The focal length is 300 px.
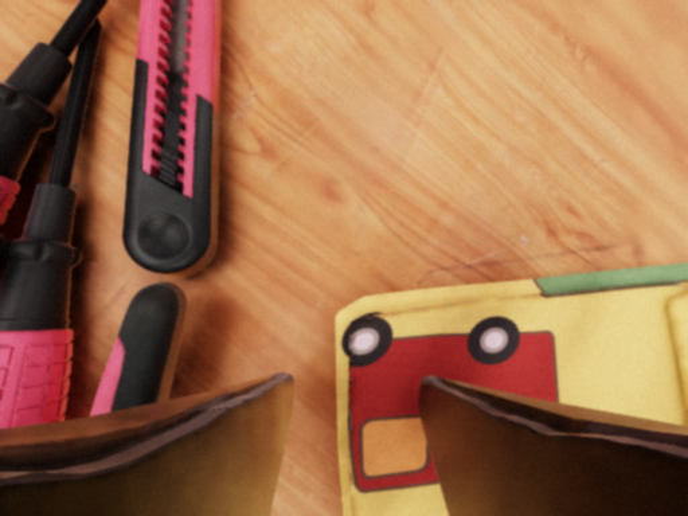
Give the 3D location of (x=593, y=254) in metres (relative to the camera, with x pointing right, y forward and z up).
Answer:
(0.109, 0.130, 0.001)

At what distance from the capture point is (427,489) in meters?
0.098

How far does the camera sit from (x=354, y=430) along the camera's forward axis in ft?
0.322

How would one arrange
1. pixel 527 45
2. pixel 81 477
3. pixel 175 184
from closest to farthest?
1. pixel 81 477
2. pixel 175 184
3. pixel 527 45

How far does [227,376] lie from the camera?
100 millimetres

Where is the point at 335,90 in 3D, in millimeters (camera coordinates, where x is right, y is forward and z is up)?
(-4, 119, 67)

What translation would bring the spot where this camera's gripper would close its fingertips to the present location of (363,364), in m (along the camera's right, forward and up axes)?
(0.003, 0.015, -0.005)

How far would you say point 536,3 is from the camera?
0.142m

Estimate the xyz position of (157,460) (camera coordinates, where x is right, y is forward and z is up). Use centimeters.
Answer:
(-1.6, 2.6, -1.8)

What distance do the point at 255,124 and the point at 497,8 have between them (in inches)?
4.95

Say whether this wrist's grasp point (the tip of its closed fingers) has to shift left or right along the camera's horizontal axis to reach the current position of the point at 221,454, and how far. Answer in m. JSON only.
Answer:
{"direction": "left", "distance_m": 0.020}

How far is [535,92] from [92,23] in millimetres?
176

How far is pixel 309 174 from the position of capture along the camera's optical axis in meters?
0.113

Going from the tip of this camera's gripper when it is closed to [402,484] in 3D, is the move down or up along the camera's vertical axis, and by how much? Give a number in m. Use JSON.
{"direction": "down", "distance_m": 0.042}

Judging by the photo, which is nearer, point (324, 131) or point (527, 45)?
point (324, 131)

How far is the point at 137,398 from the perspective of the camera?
7.4 centimetres

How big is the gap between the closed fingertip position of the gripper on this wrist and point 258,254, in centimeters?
5.2

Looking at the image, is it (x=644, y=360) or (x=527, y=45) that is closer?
(x=644, y=360)

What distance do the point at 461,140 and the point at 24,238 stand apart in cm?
15.2

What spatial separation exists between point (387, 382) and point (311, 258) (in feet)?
0.166

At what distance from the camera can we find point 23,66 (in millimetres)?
88

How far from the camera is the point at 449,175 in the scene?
0.404 ft

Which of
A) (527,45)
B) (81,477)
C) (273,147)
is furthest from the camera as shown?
(527,45)

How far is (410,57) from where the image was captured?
127 millimetres

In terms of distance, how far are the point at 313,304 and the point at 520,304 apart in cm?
7.8

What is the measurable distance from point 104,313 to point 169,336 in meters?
0.037
